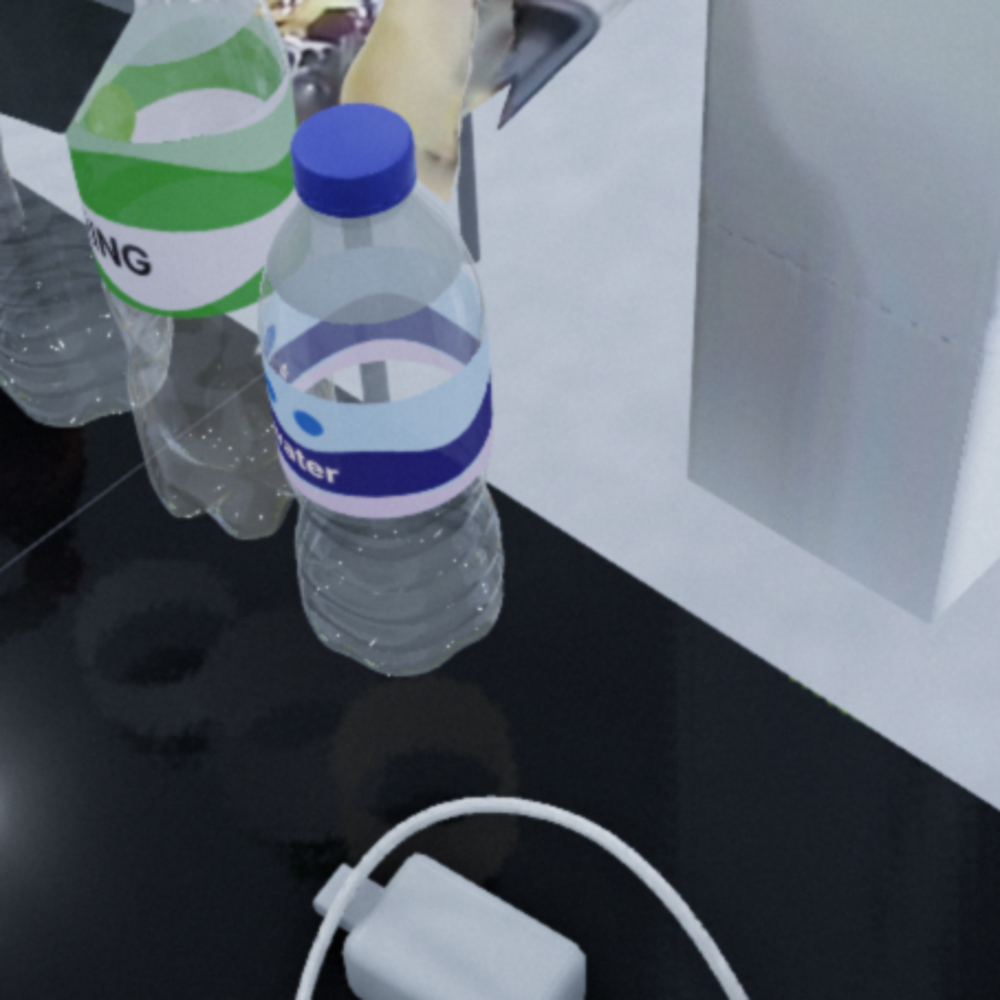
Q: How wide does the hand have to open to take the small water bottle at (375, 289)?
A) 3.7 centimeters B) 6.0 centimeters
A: B) 6.0 centimeters
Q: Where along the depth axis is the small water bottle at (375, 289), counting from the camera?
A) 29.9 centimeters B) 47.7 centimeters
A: B) 47.7 centimeters
